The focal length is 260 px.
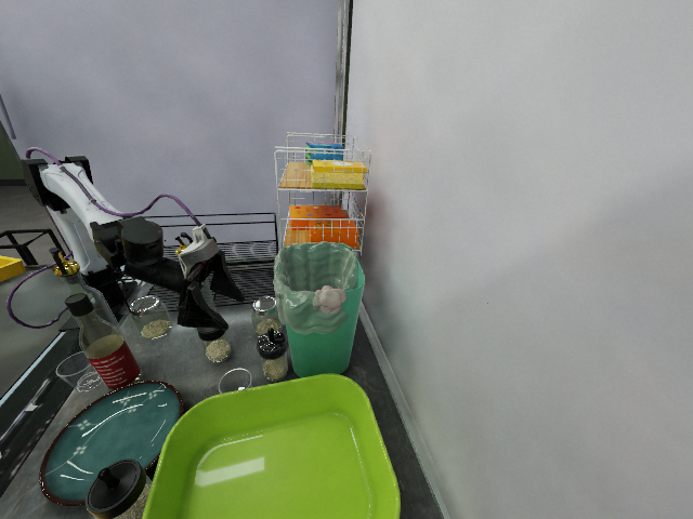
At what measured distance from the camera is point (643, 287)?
0.653 feet

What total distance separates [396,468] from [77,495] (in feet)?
1.74

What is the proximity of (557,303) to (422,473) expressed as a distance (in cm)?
42.3

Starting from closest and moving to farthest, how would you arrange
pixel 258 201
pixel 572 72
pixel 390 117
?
pixel 572 72, pixel 390 117, pixel 258 201

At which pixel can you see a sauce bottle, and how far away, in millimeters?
[110,360], 527 millimeters

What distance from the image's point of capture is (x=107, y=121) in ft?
2.64

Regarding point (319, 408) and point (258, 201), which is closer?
point (319, 408)

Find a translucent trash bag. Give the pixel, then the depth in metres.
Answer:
(312,280), 0.680 metres

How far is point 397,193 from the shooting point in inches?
23.24

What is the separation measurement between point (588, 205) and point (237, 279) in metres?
0.93

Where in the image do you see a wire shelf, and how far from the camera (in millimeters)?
(302, 182), 627 millimeters

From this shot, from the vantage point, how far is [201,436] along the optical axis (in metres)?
0.49

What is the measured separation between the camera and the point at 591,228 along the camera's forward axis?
229 mm

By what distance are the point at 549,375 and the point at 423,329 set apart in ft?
0.83

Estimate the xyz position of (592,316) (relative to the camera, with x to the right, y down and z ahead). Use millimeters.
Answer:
(218, 50, 233)

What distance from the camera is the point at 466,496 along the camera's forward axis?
0.43 metres

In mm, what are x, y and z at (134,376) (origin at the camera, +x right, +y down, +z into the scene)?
(-477, 263, 582)

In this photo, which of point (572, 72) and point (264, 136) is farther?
point (264, 136)

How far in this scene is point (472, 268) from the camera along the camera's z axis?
14.77 inches

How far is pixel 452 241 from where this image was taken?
0.42 m
